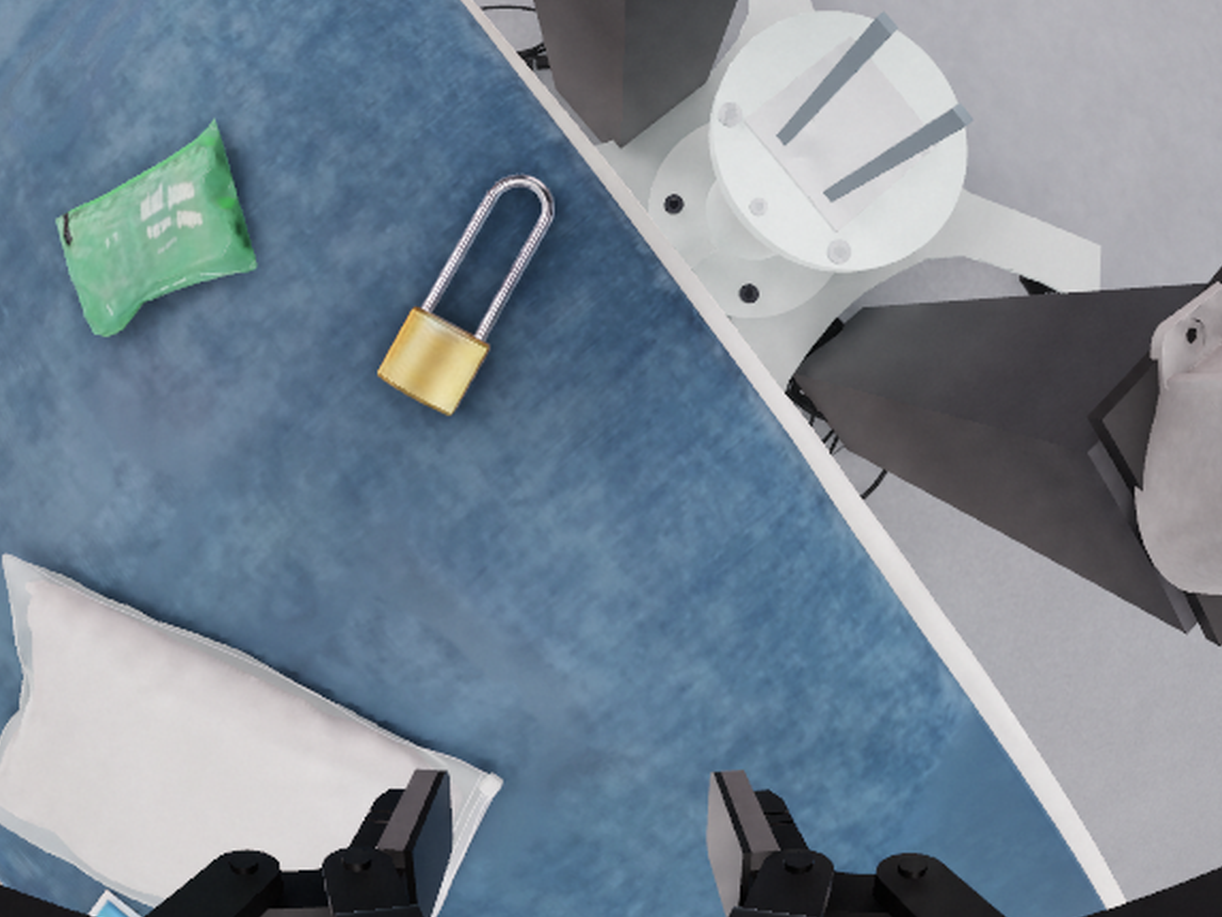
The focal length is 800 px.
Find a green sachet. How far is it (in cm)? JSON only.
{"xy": [148, 242], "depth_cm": 33.3}
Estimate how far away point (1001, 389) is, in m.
0.487
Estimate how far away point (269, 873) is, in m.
0.103
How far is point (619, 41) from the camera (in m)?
0.596
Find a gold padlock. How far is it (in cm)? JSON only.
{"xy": [414, 361], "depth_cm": 33.2}
